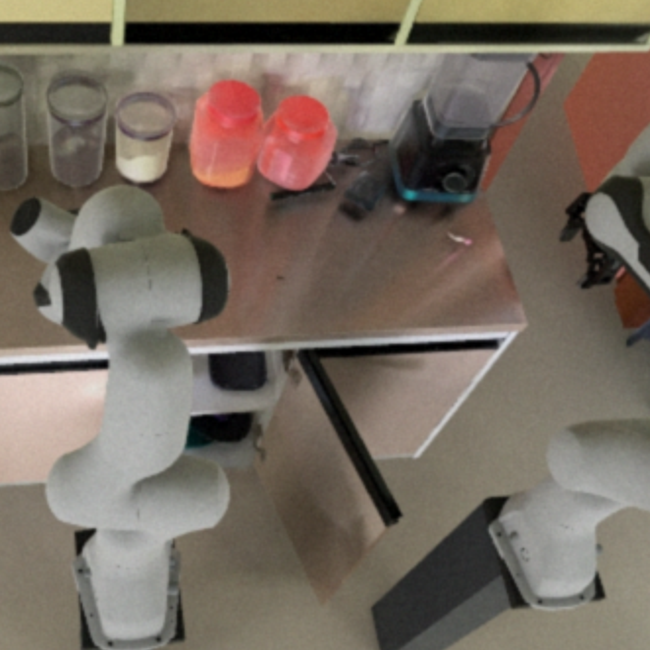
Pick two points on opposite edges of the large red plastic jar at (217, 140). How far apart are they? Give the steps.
Physical size: about 14.3 cm
Edge pixels: (190, 134), (259, 151)
Size in the image = sqrt((259 - 190)^2 + (151 - 134)^2) = 71 px
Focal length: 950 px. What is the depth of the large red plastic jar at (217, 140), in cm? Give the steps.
Depth = focal length * physical size / size in the image = 950 * 14.3 / 71 = 191.3 cm
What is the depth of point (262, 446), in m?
2.326
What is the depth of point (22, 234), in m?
1.496
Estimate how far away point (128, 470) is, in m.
1.214
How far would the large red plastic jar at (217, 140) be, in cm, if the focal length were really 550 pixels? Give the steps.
Depth = focal length * physical size / size in the image = 550 * 14.3 / 71 = 110.8 cm
